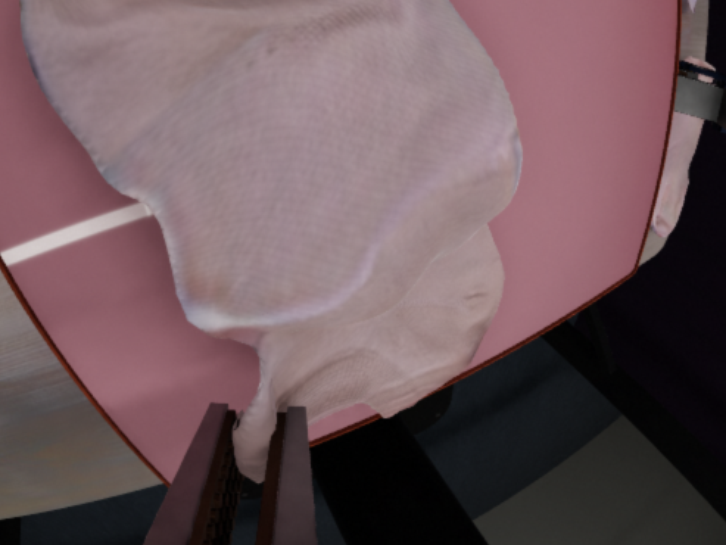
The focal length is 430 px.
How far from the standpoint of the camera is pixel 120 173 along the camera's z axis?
0.059m

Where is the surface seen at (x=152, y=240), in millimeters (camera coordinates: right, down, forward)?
(-51, -7, 94)

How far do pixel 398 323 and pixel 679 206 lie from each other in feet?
1.346

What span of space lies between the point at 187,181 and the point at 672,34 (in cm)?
21.0

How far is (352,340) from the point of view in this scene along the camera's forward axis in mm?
126

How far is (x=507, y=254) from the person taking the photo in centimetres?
15.6

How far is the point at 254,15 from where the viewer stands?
58 millimetres

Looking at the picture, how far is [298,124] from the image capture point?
0.232 feet

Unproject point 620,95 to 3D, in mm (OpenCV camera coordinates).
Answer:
(106, -70, 142)

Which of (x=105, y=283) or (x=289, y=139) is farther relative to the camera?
(x=105, y=283)

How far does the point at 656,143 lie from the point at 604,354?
1.332 metres

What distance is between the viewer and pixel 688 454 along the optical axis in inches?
37.94

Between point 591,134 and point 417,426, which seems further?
point 417,426

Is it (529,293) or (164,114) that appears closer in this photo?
(164,114)

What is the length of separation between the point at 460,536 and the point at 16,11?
0.548m

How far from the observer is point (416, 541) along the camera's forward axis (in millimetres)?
418

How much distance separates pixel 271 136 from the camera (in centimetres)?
7.0
